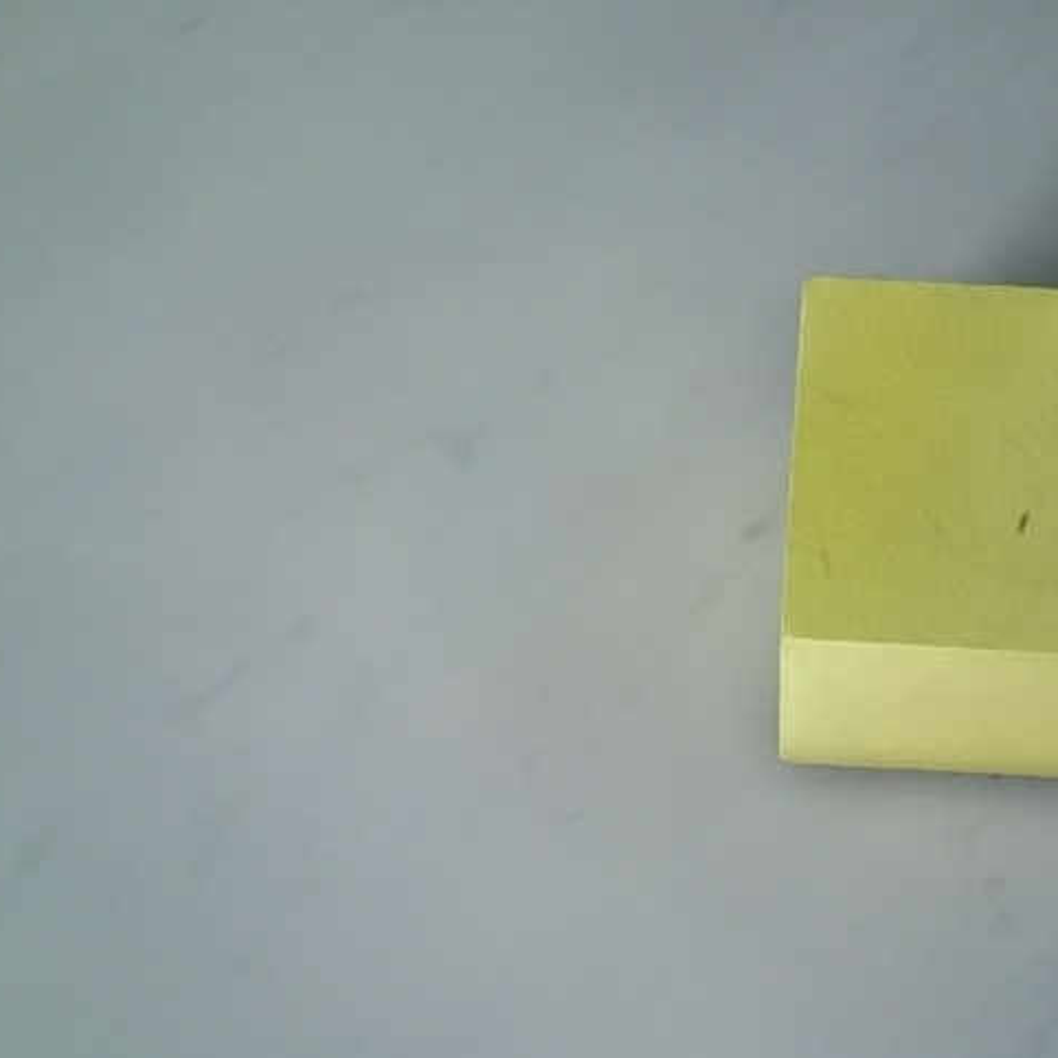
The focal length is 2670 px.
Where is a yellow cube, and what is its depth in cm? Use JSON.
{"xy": [973, 567], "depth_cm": 39.3}
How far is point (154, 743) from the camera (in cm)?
45.0
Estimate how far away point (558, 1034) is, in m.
0.431
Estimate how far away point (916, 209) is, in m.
0.483
